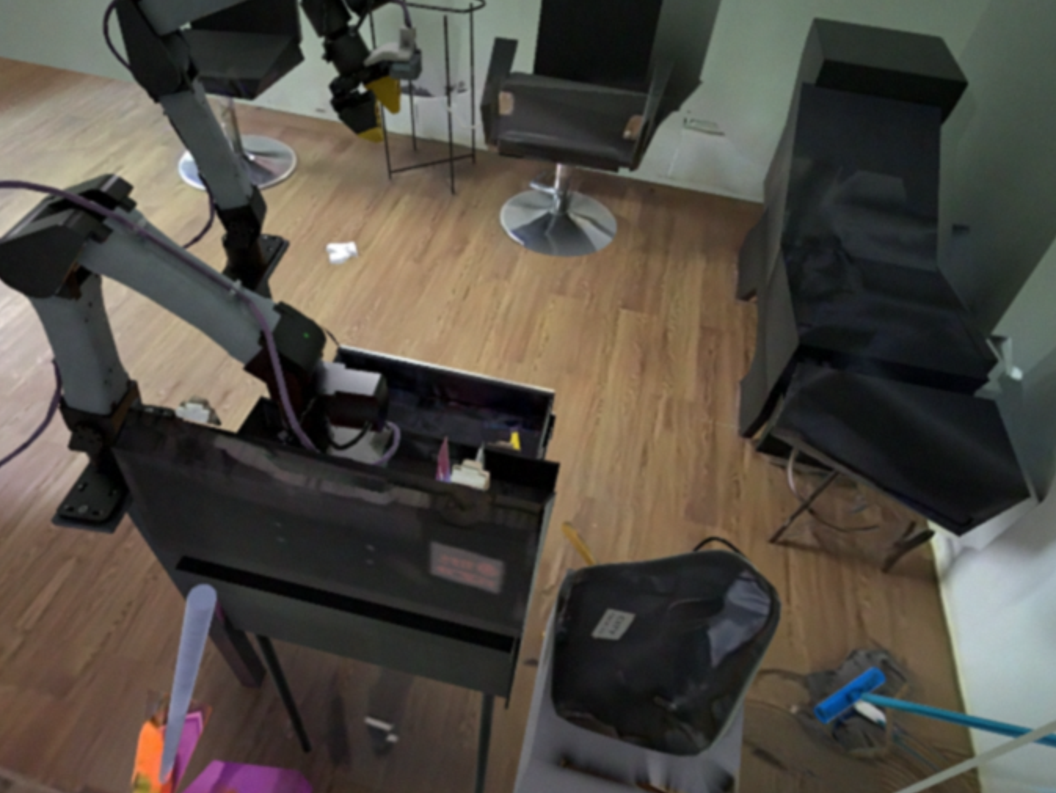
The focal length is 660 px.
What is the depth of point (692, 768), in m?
1.078
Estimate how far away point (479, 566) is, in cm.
66.8
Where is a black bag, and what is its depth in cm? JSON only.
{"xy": [684, 632], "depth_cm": 110.2}
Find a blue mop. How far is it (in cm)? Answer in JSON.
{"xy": [863, 676], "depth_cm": 161.0}
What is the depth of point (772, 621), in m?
1.143
